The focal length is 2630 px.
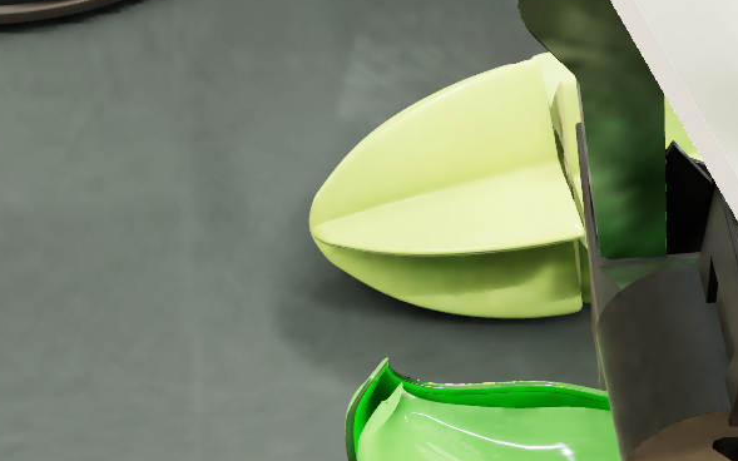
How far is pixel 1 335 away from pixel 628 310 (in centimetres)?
25.7

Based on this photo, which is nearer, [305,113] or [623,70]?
[623,70]

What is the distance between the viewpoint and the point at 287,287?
0.50 meters

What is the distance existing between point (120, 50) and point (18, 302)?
0.08m

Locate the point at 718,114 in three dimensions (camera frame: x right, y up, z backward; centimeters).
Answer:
(2.8, 0.9, -21.4)

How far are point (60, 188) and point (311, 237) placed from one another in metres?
0.05

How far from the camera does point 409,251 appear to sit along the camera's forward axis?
0.47 meters

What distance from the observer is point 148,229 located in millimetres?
514

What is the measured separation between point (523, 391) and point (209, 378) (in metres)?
0.17

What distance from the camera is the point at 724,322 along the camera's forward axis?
0.25 metres

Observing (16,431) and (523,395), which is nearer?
(523,395)

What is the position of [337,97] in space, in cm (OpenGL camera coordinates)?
(-0.6, 2.8, -54.2)

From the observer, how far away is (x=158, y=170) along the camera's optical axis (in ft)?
1.73

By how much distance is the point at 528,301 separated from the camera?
489mm

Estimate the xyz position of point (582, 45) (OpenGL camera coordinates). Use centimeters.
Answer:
(2.4, 2.1, -30.0)

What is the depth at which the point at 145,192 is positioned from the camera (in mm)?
522

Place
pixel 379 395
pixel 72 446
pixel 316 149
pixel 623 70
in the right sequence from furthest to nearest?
pixel 316 149 → pixel 72 446 → pixel 379 395 → pixel 623 70

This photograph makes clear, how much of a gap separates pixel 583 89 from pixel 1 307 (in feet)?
0.72

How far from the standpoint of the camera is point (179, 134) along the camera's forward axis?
21.05 inches

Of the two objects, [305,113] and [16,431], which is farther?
[305,113]

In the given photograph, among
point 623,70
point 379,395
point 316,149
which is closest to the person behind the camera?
point 623,70

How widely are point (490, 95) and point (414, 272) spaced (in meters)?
0.04

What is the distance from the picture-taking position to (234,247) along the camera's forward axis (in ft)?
1.67
